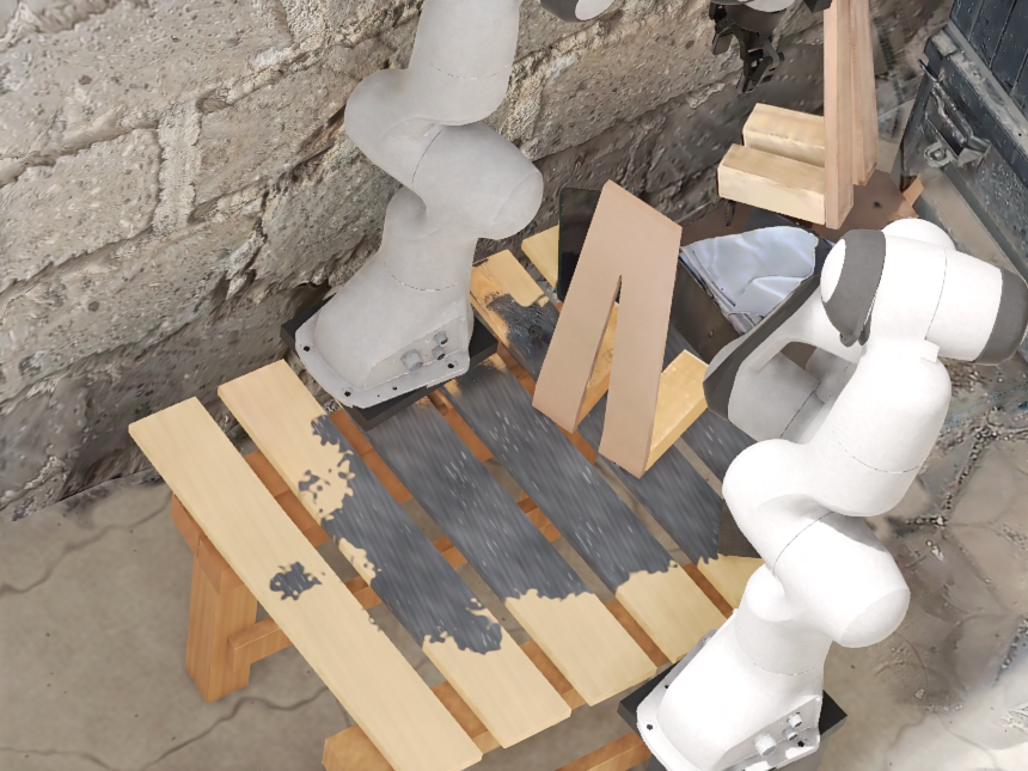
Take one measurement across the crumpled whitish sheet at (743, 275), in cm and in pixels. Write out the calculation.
True size ≈ 15.6 cm
Opposite edges: (702, 283), (814, 262)
Size in the image = √((814 − 702)² + (283 − 262)²) = 114 px
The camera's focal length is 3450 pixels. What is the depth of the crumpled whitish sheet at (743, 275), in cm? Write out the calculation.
Distance from the camera = focal length × true size / size in the image = 3450 × 15.6 / 114 = 472.1 cm
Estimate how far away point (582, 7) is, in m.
3.676
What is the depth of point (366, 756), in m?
3.926
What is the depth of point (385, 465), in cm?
415.1
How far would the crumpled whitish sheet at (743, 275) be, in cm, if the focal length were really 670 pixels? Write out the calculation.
Distance from the camera = focal length × true size / size in the image = 670 × 15.6 / 114 = 91.7 cm
